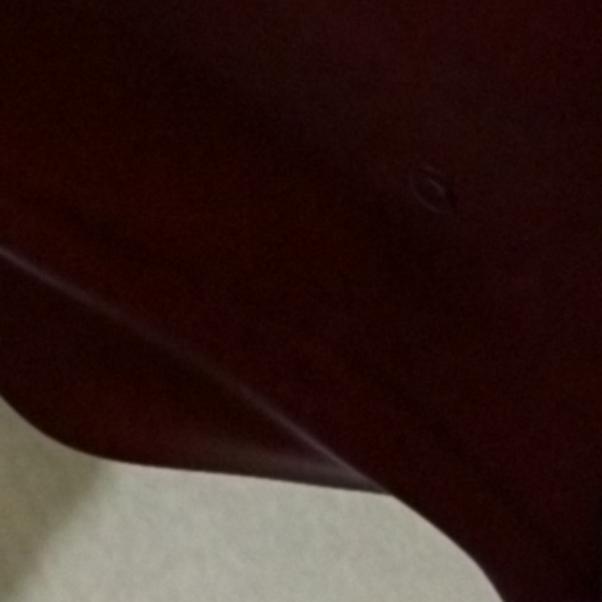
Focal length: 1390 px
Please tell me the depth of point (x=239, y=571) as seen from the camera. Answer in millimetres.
Roughly 459 millimeters from the viewpoint.

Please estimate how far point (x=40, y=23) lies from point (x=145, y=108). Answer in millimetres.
About 17 millimeters.

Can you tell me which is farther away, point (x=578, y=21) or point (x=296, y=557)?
Point (x=296, y=557), by depth.

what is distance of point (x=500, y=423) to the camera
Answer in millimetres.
About 176 millimeters.

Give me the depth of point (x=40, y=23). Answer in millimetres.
Its depth is about 176 millimeters.

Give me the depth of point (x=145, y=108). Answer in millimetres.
Point (x=145, y=108) sits about 183 millimeters away.

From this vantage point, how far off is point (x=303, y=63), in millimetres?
That's 165 millimeters.

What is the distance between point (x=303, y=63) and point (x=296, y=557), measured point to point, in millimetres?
Just about 339 millimeters.

